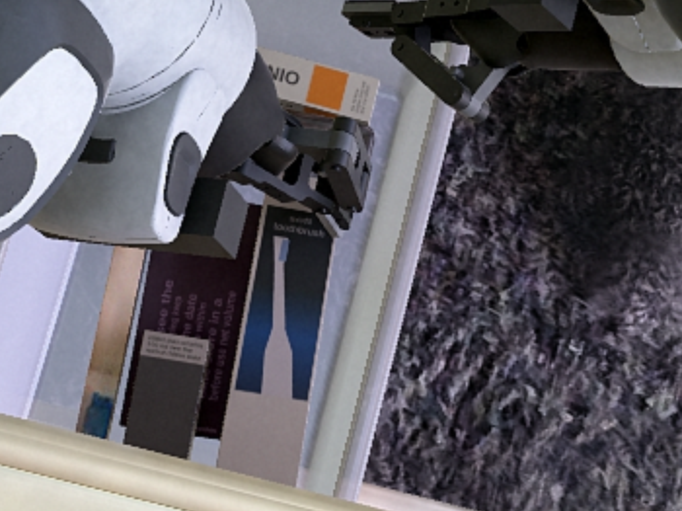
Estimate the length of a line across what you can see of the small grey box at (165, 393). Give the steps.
True span ≈ 3.8 cm
Opposite edges: (132, 387), (200, 400)
Span in the image = √((200 − 132)² + (400 − 387)²) = 69 px
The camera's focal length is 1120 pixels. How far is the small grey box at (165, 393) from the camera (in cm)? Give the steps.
Distance = focal length × true span / span in the image = 1120 × 3.8 / 69 = 61.7 cm
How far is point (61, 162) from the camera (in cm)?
37.5
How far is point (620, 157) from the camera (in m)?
0.79
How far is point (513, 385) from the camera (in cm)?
76.5
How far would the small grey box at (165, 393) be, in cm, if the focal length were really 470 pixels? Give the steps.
Distance = focal length × true span / span in the image = 470 × 3.8 / 69 = 25.9 cm
